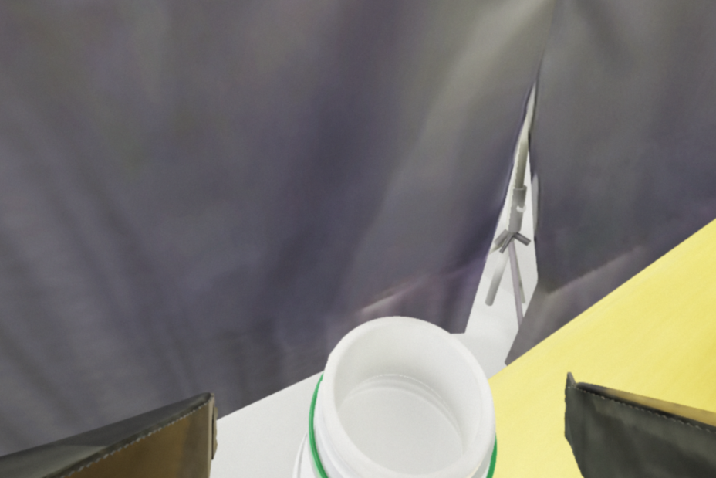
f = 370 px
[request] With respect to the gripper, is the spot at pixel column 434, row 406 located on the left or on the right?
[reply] right
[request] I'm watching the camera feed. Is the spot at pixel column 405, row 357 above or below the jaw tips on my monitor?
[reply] above
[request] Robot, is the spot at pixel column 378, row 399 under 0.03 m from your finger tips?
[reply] no
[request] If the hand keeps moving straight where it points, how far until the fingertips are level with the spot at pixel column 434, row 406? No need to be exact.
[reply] around 3 cm
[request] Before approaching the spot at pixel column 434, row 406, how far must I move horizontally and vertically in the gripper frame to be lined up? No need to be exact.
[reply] right 2 cm, down 2 cm
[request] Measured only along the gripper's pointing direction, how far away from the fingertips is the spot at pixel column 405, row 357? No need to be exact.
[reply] around 2 cm
